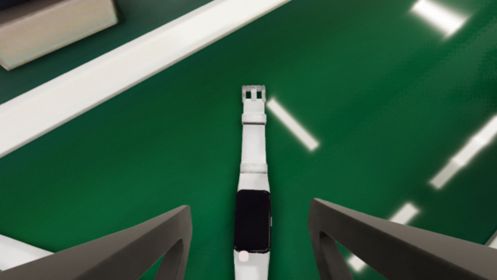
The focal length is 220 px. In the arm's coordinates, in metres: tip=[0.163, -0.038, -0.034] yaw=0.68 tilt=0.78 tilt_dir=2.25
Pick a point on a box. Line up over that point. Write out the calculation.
Box: pixel (12, 25)
Spot straight below the gripper: (248, 228)
Gap right in the image ≈ -0.197 m
Gap up in the image ≈ 0.165 m
Image right, in the arm's axes = (cos(yaw), sin(yaw)) = (cos(0.68), sin(0.68)) = (0.778, 0.629)
Image up, in the arm's axes = (-sin(yaw), cos(yaw)) = (-0.629, 0.778)
Move = gap right × image right + gap up × image up = -0.197 × (0.778, 0.629) + 0.165 × (-0.629, 0.778) = (-0.257, 0.004) m
Target = tip + move = (0.163, -0.038) + (-0.257, 0.004) = (-0.094, -0.034) m
Length of the move = √((-0.257)² + 0.004²) = 0.257 m
Lined up before moving (within 0.02 m)? 0.257 ≥ 0.02, so no
